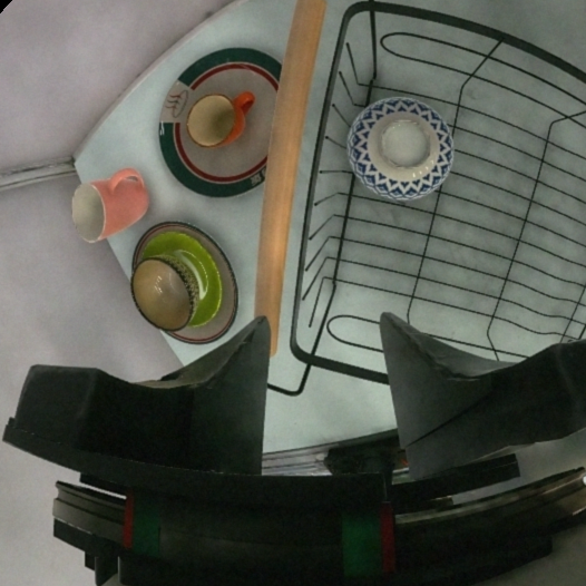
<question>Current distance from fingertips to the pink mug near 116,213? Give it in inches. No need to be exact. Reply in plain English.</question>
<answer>About 14 in from the pink mug near 116,213.</answer>
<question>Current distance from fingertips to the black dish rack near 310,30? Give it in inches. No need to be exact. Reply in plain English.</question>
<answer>About 6 in from the black dish rack.</answer>
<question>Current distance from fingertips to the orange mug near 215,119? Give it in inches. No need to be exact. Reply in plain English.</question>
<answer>About 13 in from the orange mug near 215,119.</answer>
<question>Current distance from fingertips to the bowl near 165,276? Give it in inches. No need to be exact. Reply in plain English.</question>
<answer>About 15 in from the bowl near 165,276.</answer>
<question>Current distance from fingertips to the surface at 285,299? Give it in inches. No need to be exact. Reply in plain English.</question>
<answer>About 11 in from the surface at 285,299.</answer>
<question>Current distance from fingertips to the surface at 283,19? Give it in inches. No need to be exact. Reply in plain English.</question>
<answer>About 15 in from the surface at 283,19.</answer>
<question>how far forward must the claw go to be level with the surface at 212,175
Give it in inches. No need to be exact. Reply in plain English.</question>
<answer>I'd say 11 in.</answer>
